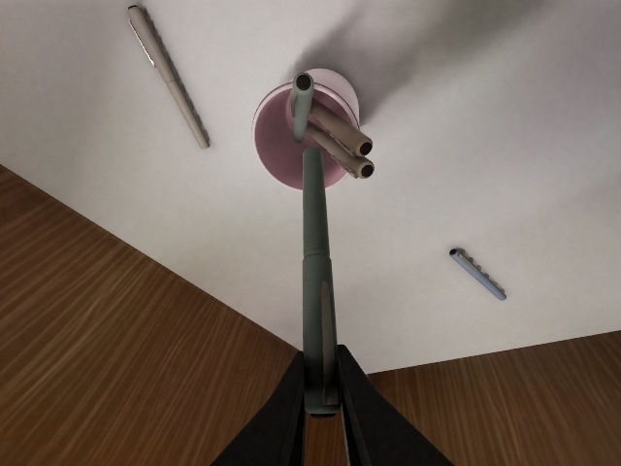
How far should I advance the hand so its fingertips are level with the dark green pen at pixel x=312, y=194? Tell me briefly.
2.1 in ahead.
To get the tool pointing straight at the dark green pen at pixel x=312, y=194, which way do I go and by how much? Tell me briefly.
Move 0.2 in left and 2.4 in up.
